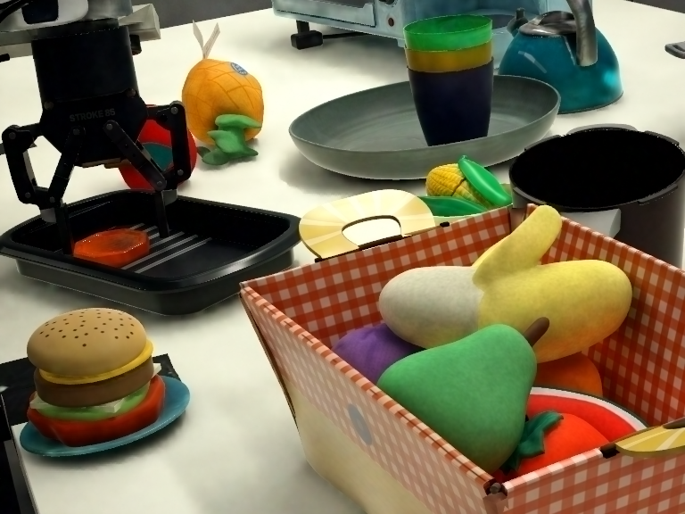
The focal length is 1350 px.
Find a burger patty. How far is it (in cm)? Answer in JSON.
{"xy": [107, 390], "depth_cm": 75.4}
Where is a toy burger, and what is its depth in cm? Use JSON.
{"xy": [70, 351], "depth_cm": 74.9}
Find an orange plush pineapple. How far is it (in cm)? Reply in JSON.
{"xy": [215, 103], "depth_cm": 129.7}
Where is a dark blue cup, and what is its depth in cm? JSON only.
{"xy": [464, 116], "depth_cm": 116.0}
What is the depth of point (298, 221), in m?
1.00
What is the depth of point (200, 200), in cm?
108.3
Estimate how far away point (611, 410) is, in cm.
63.7
